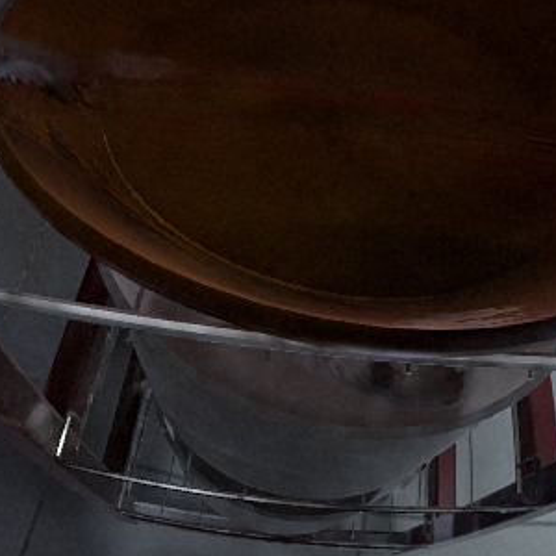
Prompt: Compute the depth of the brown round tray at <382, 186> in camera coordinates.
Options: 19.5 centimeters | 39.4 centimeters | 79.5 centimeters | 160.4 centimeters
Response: 19.5 centimeters

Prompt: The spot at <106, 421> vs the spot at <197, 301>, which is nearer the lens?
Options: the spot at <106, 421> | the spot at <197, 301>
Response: the spot at <197, 301>

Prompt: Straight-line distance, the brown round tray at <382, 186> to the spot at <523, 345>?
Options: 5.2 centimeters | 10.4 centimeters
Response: 10.4 centimeters

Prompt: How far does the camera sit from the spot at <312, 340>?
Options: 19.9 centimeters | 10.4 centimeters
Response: 10.4 centimeters

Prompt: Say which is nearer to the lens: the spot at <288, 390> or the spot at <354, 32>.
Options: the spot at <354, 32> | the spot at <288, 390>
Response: the spot at <354, 32>

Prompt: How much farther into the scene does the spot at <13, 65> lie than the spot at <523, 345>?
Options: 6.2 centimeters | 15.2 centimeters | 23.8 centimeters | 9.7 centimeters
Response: 6.2 centimeters

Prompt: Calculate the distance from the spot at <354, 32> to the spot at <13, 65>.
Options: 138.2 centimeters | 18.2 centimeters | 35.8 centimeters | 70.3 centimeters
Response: 18.2 centimeters

